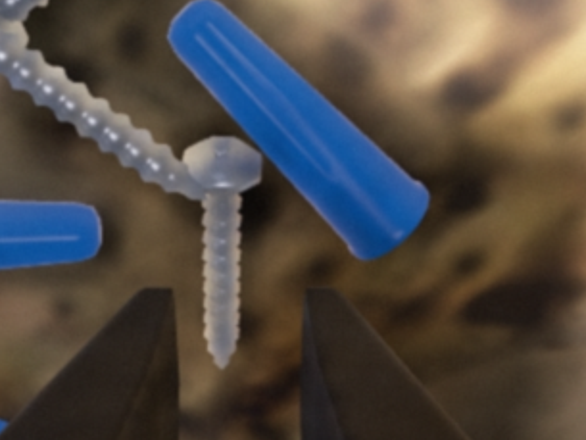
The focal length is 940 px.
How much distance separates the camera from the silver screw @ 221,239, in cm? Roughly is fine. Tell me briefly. Looks like 9 cm.
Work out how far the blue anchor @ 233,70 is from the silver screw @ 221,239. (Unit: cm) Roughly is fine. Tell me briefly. 2 cm or so.
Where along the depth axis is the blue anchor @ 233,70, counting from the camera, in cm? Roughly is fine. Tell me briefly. 8 cm from the camera.
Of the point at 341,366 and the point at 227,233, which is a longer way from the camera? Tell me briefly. The point at 227,233, by depth.
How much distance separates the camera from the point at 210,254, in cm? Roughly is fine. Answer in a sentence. The camera is 9 cm from the point at 210,254.
